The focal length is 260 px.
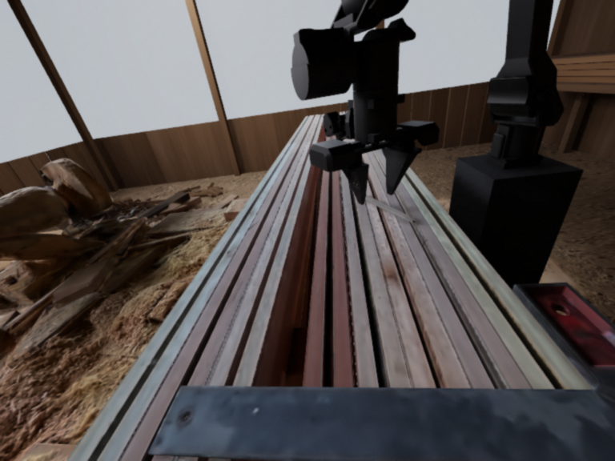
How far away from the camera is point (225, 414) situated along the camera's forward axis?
0.18 metres

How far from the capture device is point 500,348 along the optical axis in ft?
0.63

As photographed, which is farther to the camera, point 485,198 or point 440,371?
point 485,198

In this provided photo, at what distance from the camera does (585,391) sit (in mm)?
161

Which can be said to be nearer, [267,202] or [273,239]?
[273,239]

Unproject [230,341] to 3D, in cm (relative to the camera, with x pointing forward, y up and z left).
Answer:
(23.0, -9.7, 6.8)

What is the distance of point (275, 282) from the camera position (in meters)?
0.29

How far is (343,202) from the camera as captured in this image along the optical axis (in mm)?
448

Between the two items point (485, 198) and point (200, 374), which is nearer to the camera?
point (200, 374)

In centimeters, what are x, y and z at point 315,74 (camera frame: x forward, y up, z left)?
(28.1, 16.8, -0.8)

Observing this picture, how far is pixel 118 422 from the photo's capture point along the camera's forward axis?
7.45 inches

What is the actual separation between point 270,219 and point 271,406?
28.7 cm

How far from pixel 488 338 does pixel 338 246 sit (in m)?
0.18

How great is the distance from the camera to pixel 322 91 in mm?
301

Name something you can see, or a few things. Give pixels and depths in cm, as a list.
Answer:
- slat [263,328]: 23.7 cm
- grey pencil [384,206]: 39.6 cm

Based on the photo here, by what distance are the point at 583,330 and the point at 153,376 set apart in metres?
0.33

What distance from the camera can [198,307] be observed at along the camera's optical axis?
272 mm

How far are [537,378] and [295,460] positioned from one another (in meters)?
0.16
